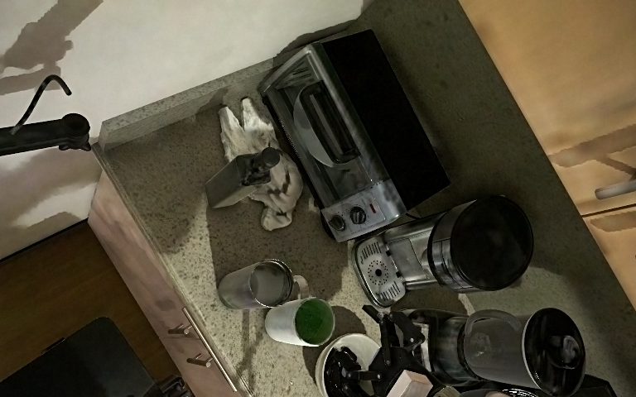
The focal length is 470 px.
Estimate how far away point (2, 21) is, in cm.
42.0
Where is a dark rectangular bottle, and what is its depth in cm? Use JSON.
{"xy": [246, 174], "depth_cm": 77.4}
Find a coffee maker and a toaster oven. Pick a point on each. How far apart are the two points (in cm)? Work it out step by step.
Coffee maker: pixel (473, 245), depth: about 82.9 cm
Toaster oven: pixel (364, 121), depth: about 92.3 cm
Gap in the image plane: about 29.6 cm
Depth gap = 92.3 - 82.9 = 9.4 cm
Straight-line distance = sqrt(gap in the image plane^2 + depth gap^2) = sqrt(29.6^2 + 9.4^2) = 31.1 cm
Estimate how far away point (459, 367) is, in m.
0.965
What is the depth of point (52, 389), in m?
0.801
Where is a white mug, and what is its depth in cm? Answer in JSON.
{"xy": [316, 313], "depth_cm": 90.0}
